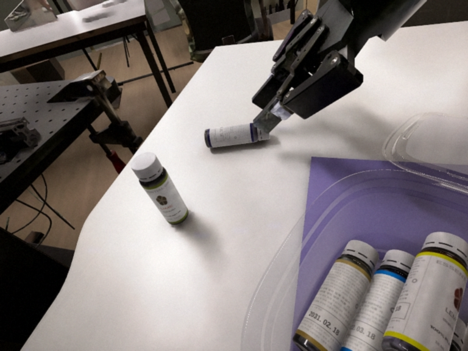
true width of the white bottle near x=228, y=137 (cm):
2
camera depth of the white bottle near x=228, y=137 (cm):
29
